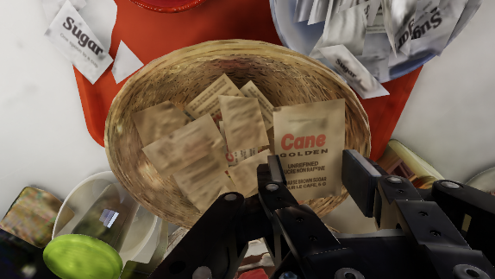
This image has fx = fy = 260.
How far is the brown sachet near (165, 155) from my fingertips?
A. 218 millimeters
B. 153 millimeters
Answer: B
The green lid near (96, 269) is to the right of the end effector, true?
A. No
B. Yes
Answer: A
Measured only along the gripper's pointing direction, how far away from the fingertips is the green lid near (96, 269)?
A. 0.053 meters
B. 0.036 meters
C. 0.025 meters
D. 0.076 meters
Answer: D
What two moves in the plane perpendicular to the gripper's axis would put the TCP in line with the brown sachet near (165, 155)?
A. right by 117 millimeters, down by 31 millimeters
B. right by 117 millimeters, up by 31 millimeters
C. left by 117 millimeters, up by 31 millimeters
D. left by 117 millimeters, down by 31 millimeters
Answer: D
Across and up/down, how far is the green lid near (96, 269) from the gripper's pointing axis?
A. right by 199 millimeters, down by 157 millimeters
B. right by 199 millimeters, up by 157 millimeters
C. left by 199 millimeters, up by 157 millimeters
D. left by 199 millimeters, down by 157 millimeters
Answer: D
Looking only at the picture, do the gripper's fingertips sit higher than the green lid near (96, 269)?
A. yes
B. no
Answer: A
